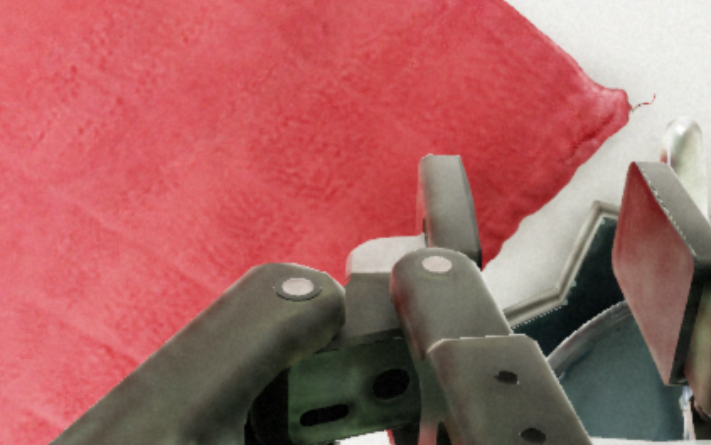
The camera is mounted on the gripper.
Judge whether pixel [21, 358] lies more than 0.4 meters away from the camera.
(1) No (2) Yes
(1)
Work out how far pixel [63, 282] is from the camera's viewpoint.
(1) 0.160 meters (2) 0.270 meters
(2)
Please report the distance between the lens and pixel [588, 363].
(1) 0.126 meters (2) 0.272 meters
(2)
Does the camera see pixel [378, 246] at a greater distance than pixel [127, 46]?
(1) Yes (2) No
(2)
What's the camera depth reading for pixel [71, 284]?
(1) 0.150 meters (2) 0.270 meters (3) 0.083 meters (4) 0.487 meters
(2)
